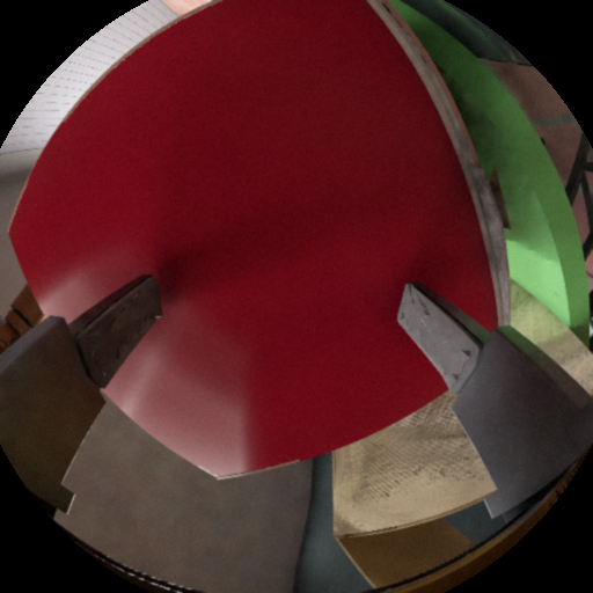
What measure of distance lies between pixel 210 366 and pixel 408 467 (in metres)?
0.209

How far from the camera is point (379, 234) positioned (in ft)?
0.237

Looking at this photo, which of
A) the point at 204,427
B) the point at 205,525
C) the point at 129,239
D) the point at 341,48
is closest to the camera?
the point at 341,48

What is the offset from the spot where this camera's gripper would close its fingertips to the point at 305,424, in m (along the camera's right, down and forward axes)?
(0.010, 0.066, 0.035)

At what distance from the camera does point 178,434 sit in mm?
108

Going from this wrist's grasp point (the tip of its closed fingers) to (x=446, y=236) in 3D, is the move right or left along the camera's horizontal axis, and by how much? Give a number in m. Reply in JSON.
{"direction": "right", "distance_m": 0.065}

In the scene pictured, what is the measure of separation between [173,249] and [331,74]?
78mm

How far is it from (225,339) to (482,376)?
0.083 meters

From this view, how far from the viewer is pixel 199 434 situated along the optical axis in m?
0.108

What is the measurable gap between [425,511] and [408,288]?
206 millimetres

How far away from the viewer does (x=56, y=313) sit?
0.244ft

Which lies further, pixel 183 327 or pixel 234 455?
pixel 234 455

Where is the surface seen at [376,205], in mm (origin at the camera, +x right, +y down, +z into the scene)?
(26, -30, 68)

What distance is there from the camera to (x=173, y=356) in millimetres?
86

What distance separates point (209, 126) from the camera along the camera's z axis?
0.173ft

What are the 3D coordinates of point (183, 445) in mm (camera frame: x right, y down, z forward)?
(-73, 96, 113)

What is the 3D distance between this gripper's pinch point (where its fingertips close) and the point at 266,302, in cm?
0.8

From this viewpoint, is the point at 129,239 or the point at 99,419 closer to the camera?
the point at 129,239

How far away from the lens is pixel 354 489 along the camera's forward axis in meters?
0.178

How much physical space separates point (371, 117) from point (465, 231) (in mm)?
59

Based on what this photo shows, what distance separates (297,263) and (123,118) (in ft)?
0.278

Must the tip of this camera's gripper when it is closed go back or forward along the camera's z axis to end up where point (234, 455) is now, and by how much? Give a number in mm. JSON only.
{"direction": "forward", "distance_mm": 45}

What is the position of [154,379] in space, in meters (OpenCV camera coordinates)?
(-0.069, 0.040, 0.091)

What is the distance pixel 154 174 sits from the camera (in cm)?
5.7

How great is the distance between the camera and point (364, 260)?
75mm

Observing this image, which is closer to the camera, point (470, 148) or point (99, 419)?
point (470, 148)

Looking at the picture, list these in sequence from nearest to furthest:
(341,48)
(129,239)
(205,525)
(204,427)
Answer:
1. (341,48)
2. (129,239)
3. (204,427)
4. (205,525)
